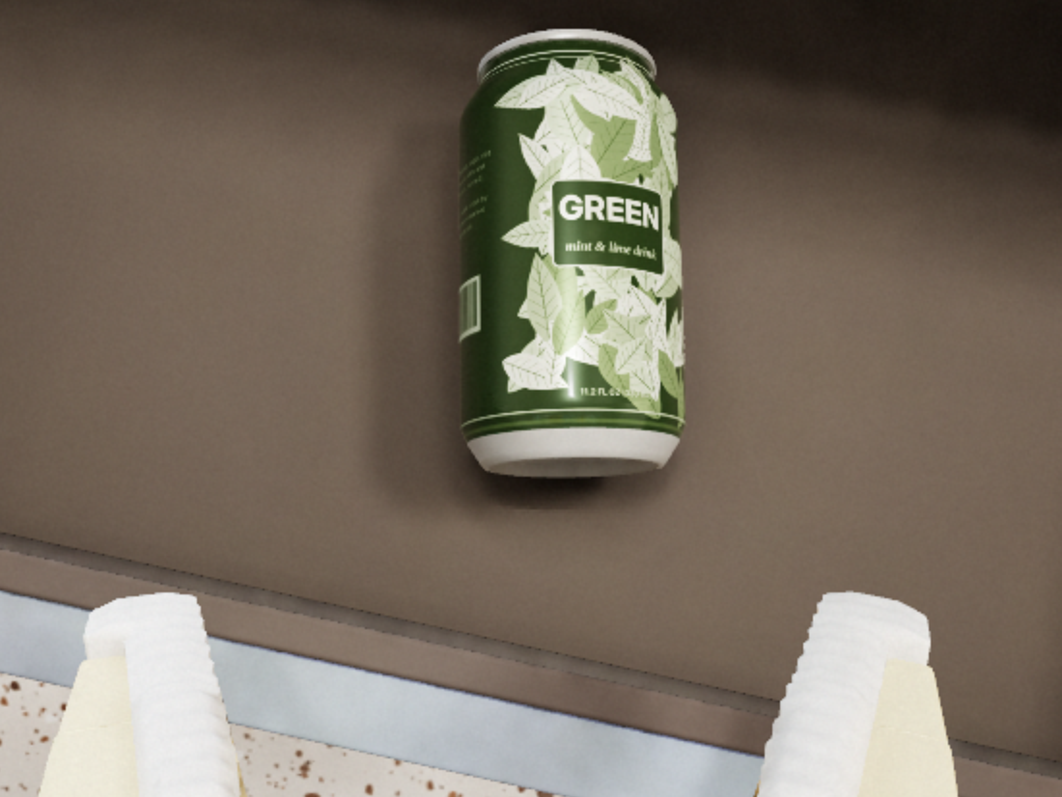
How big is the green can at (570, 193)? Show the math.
Actual size ≈ 13.1 cm
Edge pixels: (569, 29), (573, 476)
Size in the image = √((573 − 569)² + (476 − 29)²) = 447 px
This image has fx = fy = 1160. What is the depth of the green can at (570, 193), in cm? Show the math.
Depth = focal length × actual size / size in the image = 1160 × 13.1 / 447 = 34.0 cm
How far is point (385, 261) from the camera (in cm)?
37.9
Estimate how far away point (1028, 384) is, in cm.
37.5
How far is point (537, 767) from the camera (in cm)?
26.2
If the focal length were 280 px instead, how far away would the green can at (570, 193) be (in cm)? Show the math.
Depth = focal length × actual size / size in the image = 280 × 13.1 / 447 = 8.2 cm
